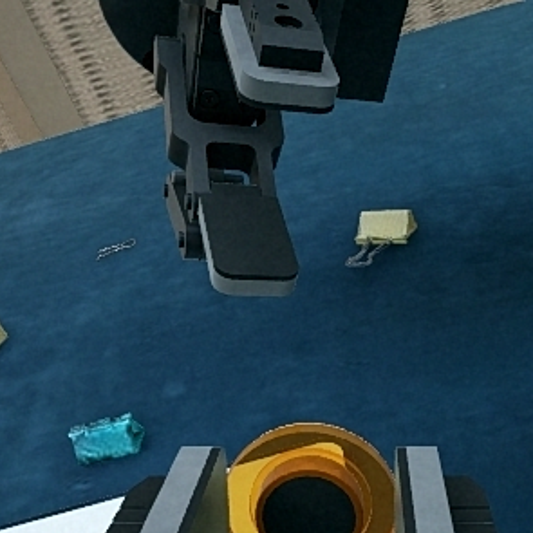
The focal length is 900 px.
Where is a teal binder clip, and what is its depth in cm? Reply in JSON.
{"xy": [103, 447], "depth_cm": 43.6}
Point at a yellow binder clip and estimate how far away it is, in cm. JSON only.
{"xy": [387, 230], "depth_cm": 53.6}
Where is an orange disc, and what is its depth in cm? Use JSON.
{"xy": [342, 494], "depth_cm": 14.8}
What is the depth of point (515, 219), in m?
0.522
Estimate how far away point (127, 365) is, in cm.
50.4
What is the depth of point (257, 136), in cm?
27.2
